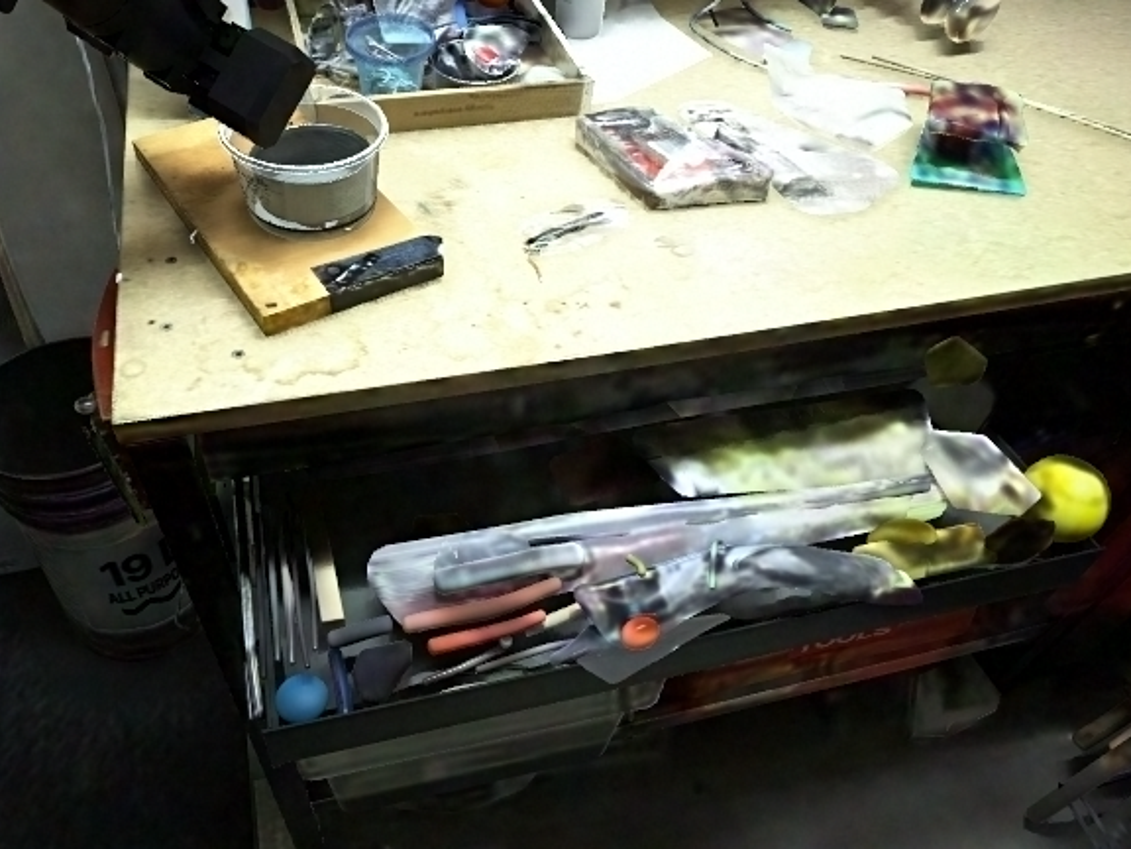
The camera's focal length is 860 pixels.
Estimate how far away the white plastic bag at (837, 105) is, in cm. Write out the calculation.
Actual span ≈ 13.2 cm
Edge pixels: (769, 82), (907, 129)
Span in pixels = sqrt((907 - 769)^2 + (129 - 82)^2) = 146 px
Distance = focal length * actual span / span in pixels = 860 * 13.2 / 146 = 77.8 cm
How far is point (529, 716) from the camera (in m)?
0.906
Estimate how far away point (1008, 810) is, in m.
1.306
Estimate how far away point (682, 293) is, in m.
0.637
